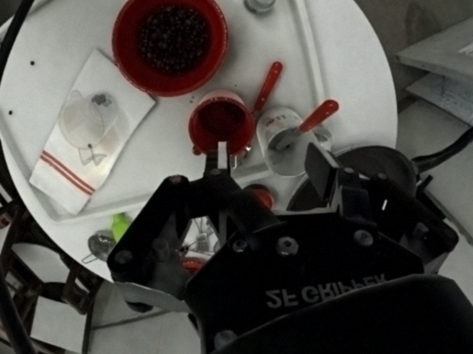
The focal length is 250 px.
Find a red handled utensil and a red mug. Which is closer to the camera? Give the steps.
Red handled utensil: pixel (333, 106), depth ≈ 23.4 cm
Red mug: pixel (207, 137), depth ≈ 40.1 cm
Depths: 23.4 < 40.1
Answer: red handled utensil
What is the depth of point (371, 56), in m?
0.376
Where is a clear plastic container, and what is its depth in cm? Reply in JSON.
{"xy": [75, 114], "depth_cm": 36.5}
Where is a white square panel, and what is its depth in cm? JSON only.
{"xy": [52, 319], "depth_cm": 109.7}
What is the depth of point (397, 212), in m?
0.098
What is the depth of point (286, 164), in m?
0.394
